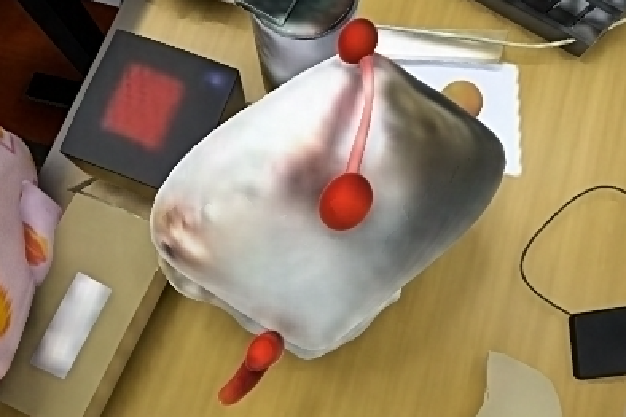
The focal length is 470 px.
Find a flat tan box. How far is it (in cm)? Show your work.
Position in the image: (91, 279)
Edges: (36, 288), (143, 328)
Span in the image = sqrt((143 - 36)**2 + (328 - 288)**2) = 114 px
True span ~ 8.5 cm
Depth = focal length * true span / span in the image = 470 * 8.5 / 114 = 35.0 cm
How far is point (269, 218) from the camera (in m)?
0.216
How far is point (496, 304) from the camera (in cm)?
39.5
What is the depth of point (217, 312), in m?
0.398
